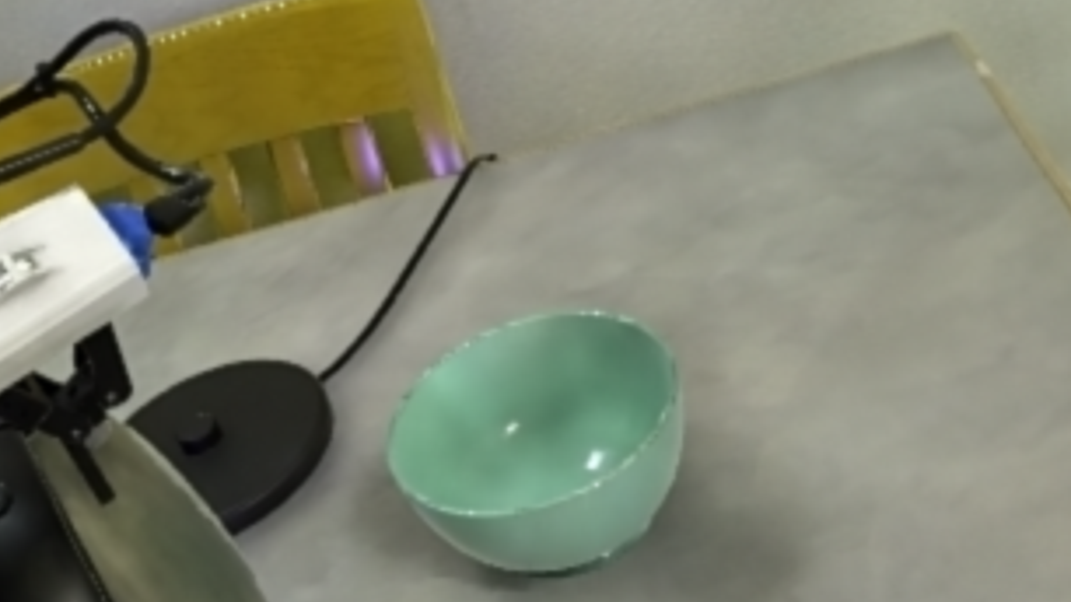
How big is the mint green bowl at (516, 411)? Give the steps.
Actual span ≈ 14.8 cm
Opposite edges: (385, 444), (682, 444)
Span in pixels = 682 − 385 = 297 px
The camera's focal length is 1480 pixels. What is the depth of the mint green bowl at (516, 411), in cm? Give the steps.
Distance from the camera = focal length × actual span / span in pixels = 1480 × 14.8 / 297 = 73.8 cm
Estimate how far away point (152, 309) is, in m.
1.099
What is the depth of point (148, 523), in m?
0.633
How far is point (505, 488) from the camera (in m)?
0.771
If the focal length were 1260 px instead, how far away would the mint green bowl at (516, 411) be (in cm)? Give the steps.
Distance from the camera = focal length × actual span / span in pixels = 1260 × 14.8 / 297 = 62.8 cm
